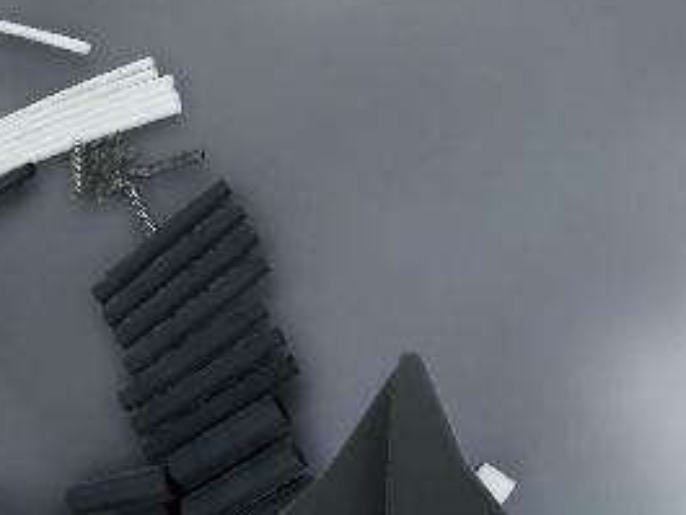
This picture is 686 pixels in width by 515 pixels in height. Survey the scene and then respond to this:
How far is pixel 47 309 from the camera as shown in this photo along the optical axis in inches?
6.71

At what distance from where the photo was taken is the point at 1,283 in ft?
0.580

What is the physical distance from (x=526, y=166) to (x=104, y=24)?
0.528ft

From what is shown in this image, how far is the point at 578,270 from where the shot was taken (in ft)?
0.468

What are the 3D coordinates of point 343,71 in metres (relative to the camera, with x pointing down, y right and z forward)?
(-0.057, -0.001, 0.169)

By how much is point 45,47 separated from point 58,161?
0.056m

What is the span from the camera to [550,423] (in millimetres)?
135

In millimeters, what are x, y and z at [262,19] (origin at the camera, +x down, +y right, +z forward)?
(-79, -29, 180)

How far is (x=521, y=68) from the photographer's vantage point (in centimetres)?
16.0

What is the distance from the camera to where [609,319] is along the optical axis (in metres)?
0.138

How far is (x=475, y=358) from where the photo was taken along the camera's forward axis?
143 millimetres

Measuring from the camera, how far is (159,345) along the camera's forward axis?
0.151 meters

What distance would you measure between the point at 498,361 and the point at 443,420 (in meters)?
0.086

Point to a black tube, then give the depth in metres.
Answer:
(249, 485), 0.136 metres

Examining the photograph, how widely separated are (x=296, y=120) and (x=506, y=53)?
0.066 m
